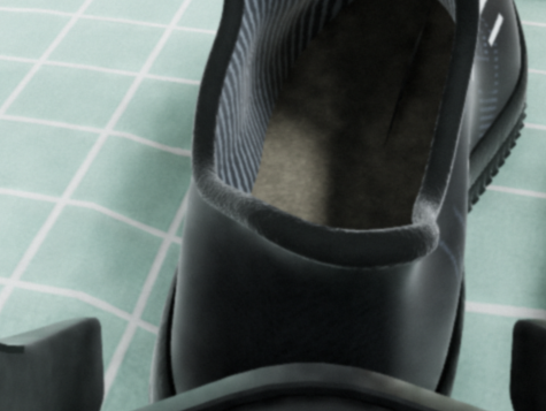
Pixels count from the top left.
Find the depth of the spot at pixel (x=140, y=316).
roughly 24.9 cm
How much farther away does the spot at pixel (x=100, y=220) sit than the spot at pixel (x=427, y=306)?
roughly 11.5 cm
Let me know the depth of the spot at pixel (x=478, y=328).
roughly 24.0 cm
